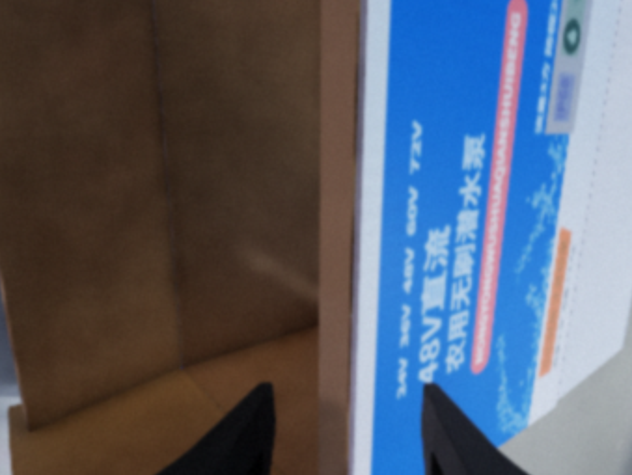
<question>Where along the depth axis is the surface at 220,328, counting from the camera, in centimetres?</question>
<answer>40.4cm</answer>
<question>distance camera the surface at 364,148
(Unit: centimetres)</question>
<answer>15.7cm</answer>
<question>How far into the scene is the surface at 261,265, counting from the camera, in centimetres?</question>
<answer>41.2cm</answer>
